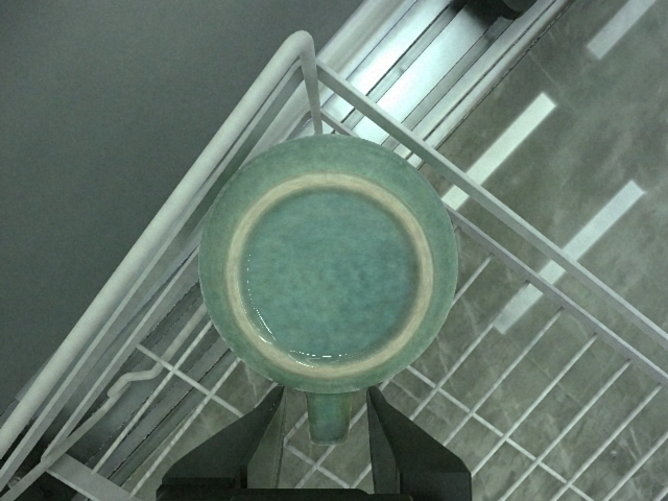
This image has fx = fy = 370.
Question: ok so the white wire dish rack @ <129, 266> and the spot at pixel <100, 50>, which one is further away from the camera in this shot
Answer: the spot at pixel <100, 50>

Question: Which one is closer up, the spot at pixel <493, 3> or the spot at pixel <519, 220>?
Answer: the spot at pixel <519, 220>

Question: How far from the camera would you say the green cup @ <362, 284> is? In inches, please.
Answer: 5.1 inches

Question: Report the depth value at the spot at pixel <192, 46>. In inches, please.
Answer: 9.5 inches

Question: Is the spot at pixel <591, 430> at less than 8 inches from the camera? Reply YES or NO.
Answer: NO

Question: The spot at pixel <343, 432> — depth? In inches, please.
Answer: 6.4 inches

